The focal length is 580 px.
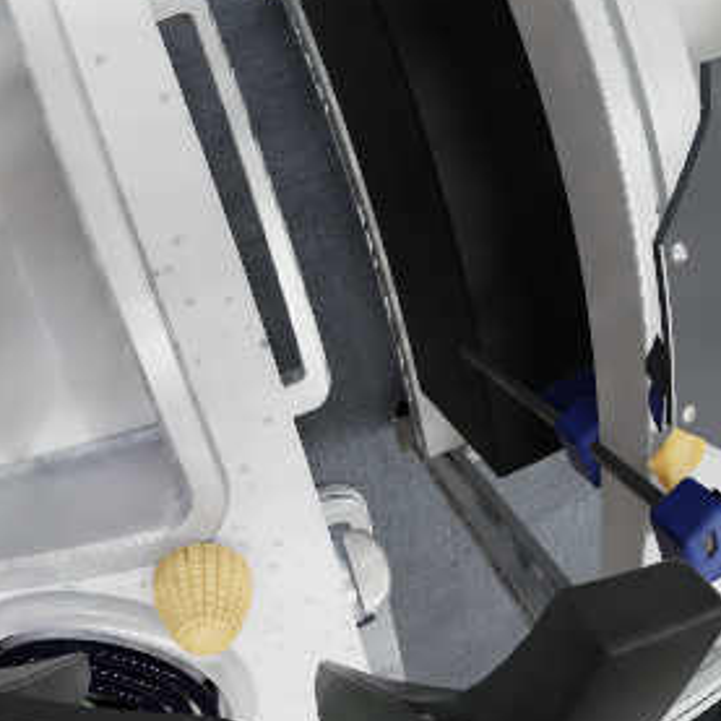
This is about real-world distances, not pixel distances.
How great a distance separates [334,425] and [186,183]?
0.690 metres

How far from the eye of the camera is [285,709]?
0.229m

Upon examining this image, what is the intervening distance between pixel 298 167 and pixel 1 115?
0.543 meters

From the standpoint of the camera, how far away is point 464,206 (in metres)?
0.375

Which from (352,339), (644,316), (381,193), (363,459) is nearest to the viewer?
(644,316)

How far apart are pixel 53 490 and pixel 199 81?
588mm

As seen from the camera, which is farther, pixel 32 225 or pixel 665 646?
pixel 32 225

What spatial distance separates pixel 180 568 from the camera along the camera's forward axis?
17.5 cm

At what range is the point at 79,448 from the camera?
23.4 cm

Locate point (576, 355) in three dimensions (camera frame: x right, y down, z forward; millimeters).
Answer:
(169, 1, 434)

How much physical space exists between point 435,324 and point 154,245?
35.6cm

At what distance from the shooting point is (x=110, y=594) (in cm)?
19.0

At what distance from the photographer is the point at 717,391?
20.2cm

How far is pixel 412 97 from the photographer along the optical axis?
0.345 meters

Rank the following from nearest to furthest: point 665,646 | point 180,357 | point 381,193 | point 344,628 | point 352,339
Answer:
point 665,646 < point 180,357 < point 344,628 < point 381,193 < point 352,339

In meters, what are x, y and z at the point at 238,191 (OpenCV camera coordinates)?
(-0.150, -0.211, 0.692)

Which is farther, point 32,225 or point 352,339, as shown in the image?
point 352,339

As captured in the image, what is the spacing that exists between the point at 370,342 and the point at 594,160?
624 mm

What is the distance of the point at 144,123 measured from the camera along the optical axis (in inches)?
5.63

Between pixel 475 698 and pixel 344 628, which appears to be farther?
pixel 344 628

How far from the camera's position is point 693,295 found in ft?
0.604

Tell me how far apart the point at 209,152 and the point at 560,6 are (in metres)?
0.592

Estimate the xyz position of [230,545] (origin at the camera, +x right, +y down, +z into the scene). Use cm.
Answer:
(-4.2, 6.5, 19.3)
